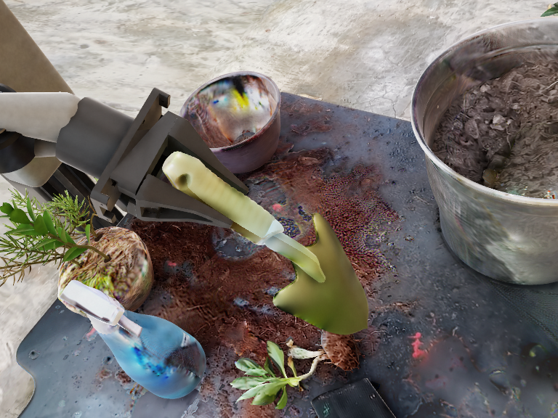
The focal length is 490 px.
Input: Depth to the small plant at [345, 358], please. Report lengths in metres.
Output: 0.583 m
Input: Depth to the grey bucket at [479, 107], please. Report lengths in metres.
Output: 0.604 m
Input: Depth to the surface at [535, 14], please. Report lengths in metres.
Output: 1.949 m
Input: Depth to the green trowel at [326, 277], please. Report lengths in metres.
Output: 0.491 m
Input: Depth to the blue spray bottle at [181, 358], please. Report lengths in metres.
Output: 0.594 m
Input: Depth to the surface at [413, 390], please. Report lengths in metres.
Output: 0.582 m
Input: What's the z-distance of the surface at [5, 350] from the camera? Report lengths in metres.
Output: 1.647 m
